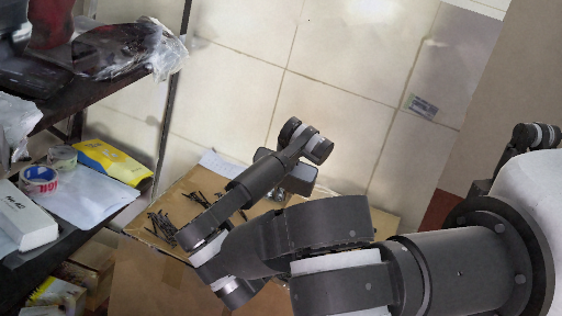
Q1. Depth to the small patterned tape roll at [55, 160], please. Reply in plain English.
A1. The camera is 5.7 feet from the small patterned tape roll at [55, 160].

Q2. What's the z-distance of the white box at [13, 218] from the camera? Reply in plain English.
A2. 4.8 feet or so.

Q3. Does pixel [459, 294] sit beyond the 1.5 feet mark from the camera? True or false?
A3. true

